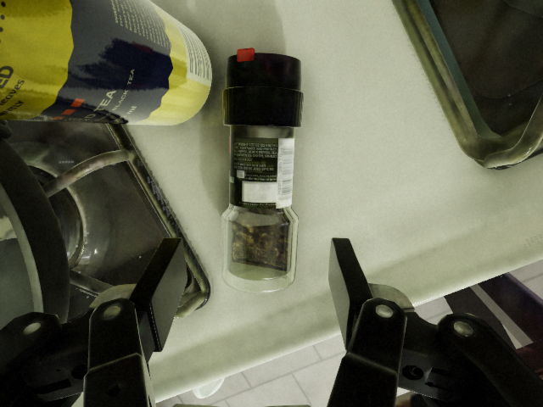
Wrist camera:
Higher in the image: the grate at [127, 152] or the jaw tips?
The grate at [127, 152].

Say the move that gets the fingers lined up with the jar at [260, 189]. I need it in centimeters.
0.1 cm right, 1.4 cm up.

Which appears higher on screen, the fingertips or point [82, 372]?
The fingertips.

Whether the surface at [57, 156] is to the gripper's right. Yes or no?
No.

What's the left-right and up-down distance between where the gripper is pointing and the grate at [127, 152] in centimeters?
8.2 cm left, 1.9 cm up.

